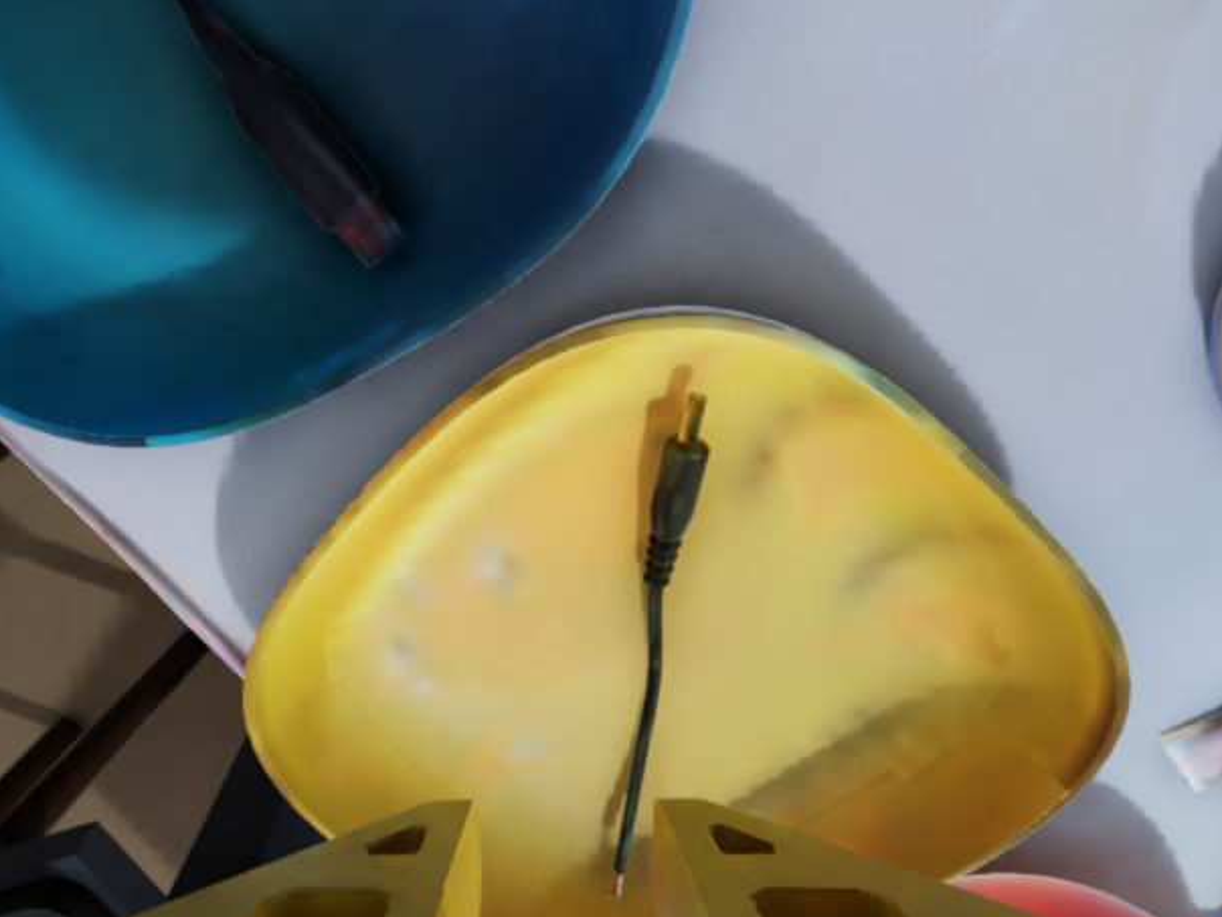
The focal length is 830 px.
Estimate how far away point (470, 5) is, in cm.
12.7
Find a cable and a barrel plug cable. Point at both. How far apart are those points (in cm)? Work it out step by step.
Cable: at (326, 156), depth ≈ 13.0 cm
Barrel plug cable: at (674, 505), depth ≈ 15.4 cm
Offset in the image plane ≈ 8.0 cm
Depth offset = 15.4 - 13.0 = 2.4 cm
Total distance = √(offset in the image plane² + depth offset²) = √(8.0² + 2.4²) = 8.4 cm
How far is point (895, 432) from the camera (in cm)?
14.1
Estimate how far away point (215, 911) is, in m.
0.068
